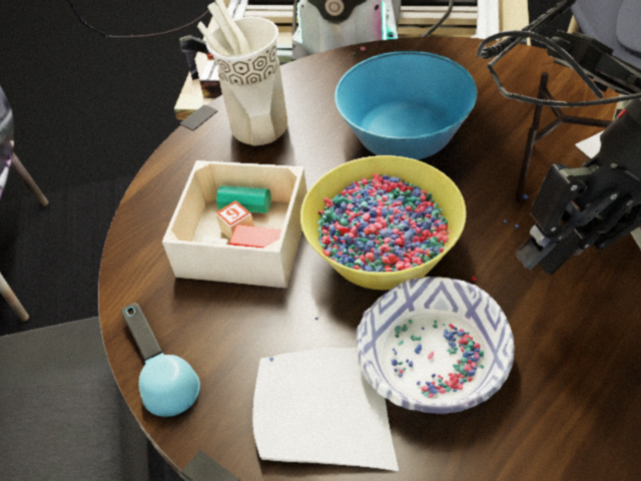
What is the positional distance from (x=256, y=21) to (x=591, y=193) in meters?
0.49

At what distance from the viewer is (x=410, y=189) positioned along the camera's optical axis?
2.817 feet

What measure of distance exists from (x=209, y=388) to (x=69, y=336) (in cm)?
98.5

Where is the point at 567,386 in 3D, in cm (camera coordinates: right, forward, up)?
(23.7, 72.2, -14.0)

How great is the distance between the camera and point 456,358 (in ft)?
2.46

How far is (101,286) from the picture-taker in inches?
33.70

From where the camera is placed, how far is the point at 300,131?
100.6 cm

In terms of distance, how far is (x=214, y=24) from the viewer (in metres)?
1.49

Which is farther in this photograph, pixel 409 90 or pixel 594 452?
pixel 409 90

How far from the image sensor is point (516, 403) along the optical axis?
2.345 feet

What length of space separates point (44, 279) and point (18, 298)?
94 millimetres

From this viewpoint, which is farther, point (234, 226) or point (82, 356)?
point (82, 356)

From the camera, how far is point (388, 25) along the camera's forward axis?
1312 mm

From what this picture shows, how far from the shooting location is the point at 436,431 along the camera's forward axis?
702 millimetres

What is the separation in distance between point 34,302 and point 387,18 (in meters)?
1.46

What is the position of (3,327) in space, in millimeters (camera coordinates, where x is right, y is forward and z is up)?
(-926, 2159, -253)
